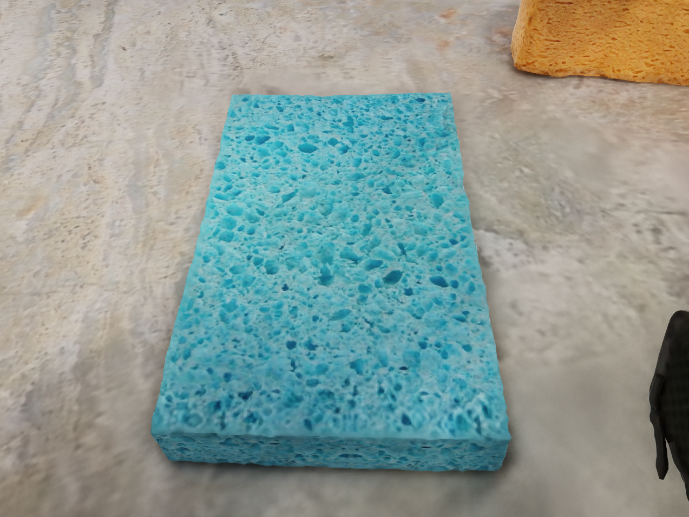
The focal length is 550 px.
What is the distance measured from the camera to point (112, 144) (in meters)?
0.200

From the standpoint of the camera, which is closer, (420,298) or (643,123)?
(420,298)

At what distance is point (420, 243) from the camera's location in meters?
0.146

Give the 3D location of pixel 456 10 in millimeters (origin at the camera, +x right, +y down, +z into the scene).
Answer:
(52, -115, 255)

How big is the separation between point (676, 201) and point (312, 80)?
0.456 feet

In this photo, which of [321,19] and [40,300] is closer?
[40,300]

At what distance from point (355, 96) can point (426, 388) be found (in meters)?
0.109

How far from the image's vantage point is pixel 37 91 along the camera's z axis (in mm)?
222

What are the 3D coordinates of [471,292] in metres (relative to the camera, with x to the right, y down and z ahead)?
(0.031, 0.008, 0.135)

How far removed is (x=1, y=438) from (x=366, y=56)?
18.7cm

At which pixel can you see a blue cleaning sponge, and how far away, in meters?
[276, 345], 0.128 meters

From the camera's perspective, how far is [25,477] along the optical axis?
4.97 inches

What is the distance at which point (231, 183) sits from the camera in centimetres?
16.2

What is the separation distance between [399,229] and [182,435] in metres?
0.075

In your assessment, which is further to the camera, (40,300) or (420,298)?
(40,300)

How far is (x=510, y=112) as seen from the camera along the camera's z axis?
206 millimetres

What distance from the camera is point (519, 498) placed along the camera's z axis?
12.1 cm

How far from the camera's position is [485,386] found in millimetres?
120
